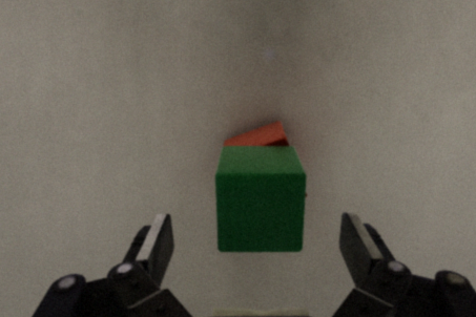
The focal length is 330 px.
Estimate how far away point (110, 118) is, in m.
0.271
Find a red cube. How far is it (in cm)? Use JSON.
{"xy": [271, 133], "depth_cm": 24.2}
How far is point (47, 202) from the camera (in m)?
0.293
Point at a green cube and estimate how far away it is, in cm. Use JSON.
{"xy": [259, 203], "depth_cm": 18.2}
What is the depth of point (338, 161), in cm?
28.2
